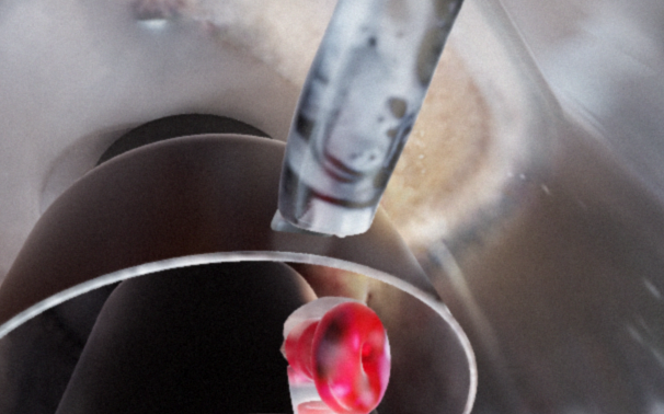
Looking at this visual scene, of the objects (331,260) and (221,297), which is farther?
(221,297)

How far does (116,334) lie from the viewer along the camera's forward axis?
0.210 metres

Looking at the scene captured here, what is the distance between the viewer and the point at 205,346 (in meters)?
0.191

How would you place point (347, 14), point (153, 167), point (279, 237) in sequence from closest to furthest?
point (347, 14), point (279, 237), point (153, 167)

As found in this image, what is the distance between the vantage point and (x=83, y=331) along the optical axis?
0.904 feet

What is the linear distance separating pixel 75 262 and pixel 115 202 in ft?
0.094

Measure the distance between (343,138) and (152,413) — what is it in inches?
3.96

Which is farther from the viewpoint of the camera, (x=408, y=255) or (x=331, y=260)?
(x=408, y=255)

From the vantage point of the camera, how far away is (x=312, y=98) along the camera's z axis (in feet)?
0.433

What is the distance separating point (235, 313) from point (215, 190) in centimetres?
5.3

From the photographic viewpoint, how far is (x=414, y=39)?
122 mm

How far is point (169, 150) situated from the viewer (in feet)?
0.680

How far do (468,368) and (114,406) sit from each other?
0.124 meters

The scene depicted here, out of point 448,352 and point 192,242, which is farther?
point 448,352

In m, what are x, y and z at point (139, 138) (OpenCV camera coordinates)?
(-0.089, -0.032, 0.263)

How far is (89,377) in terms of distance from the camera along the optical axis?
0.197m

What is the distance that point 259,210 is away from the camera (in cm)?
17.3

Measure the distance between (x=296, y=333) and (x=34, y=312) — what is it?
73mm

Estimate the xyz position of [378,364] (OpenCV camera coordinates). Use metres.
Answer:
(0.009, 0.031, 0.110)

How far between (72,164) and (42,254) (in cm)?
11.5

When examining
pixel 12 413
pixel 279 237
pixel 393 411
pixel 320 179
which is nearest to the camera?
pixel 320 179

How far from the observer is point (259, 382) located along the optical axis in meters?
0.179

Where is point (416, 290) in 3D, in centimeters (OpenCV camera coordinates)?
(2.6, 2.6, 17.5)
